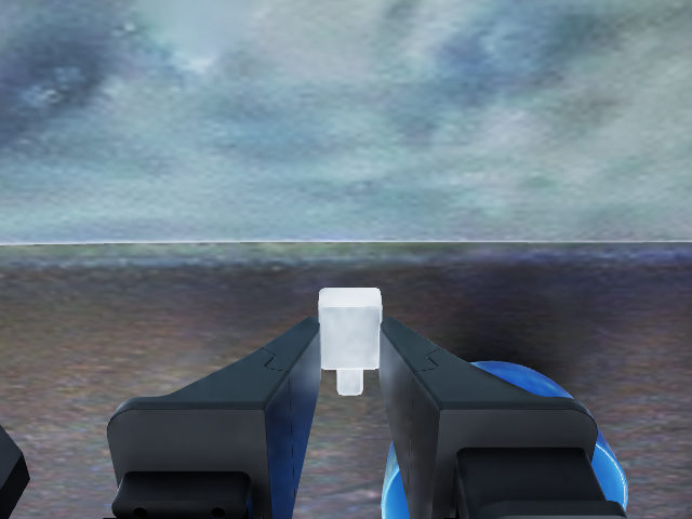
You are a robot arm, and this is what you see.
Depth estimate for the small white block near column 357, row 353, please.
Options: 18.8 cm | 9.2 cm
18.8 cm
If I drew a straight line from the small white block near column 357, row 353 to point column 63, row 258, how long would it be?
Options: 50.7 cm | 13.4 cm | 26.1 cm
13.4 cm
Verify: point column 63, row 258 has smaller depth from the camera than point column 349, row 363.
Options: No | Yes
No
How far away does point column 117, row 402 sit from the point where this was shot?
Options: 60.1 cm | 29.4 cm | 14.3 cm | 7.0 cm
29.4 cm
Estimate the distance from the camera to point column 673, row 287.
Options: 53.3 cm | 25.6 cm
25.6 cm
